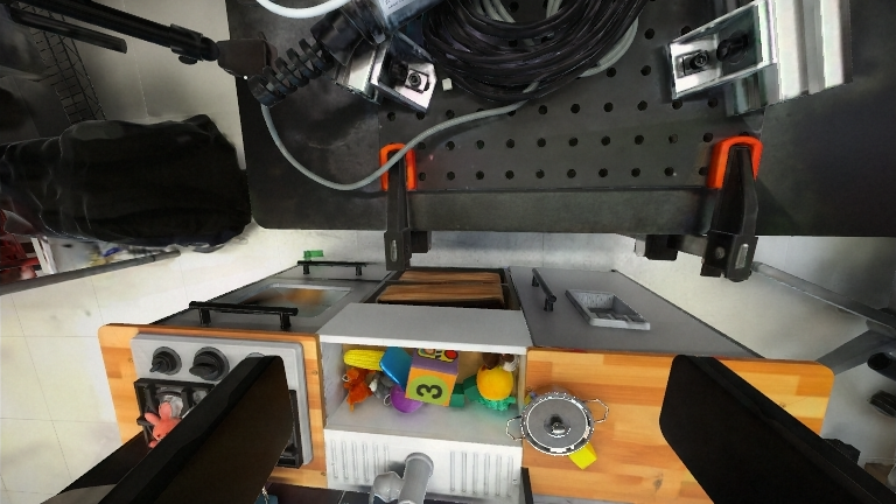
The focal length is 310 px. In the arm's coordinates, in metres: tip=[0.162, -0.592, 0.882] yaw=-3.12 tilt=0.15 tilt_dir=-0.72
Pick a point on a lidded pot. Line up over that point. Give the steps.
Lidded pot: at (560, 387)
Spot straight below the gripper: (483, 204)
Error right in the picture ~ 0.118 m
Error up in the picture ~ -0.233 m
Picture right, in the arm's axes = (cos(yaw), sin(yaw)) = (cos(-3.12), sin(-3.12)) = (-1.000, -0.022)
Picture up, in the arm's axes = (-sin(yaw), cos(yaw)) = (0.022, -1.000)
Move = error right * picture right + error up * picture up = 0.118 * (-1.000, -0.022) + (-0.233) * (0.022, -1.000) = (-0.123, 0.230) m
New position = tip + move = (0.162, -0.592) + (-0.123, 0.230) = (0.039, -0.362) m
Length of the move = sqrt((-0.123)**2 + 0.230**2) = 0.261 m
Lined up to begin with (within 0.02 m)? 0.261 >= 0.02, so no
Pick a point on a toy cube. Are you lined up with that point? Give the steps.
Toy cube: at (427, 366)
Spot straight below the gripper: (483, 204)
Error right in the picture ~ -0.079 m
Error up in the picture ~ -0.229 m
Picture right, in the arm's axes = (cos(yaw), sin(yaw)) = (cos(-3.12), sin(-3.12)) = (-1.000, -0.022)
Picture up, in the arm's axes = (-sin(yaw), cos(yaw)) = (0.022, -1.000)
Move = error right * picture right + error up * picture up = -0.079 * (-1.000, -0.022) + (-0.229) * (0.022, -1.000) = (0.074, 0.231) m
New position = tip + move = (0.162, -0.592) + (0.074, 0.231) = (0.236, -0.361) m
Length of the move = sqrt(0.074**2 + 0.231**2) = 0.243 m
Lined up (within 0.02 m)? 0.243 >= 0.02, so no
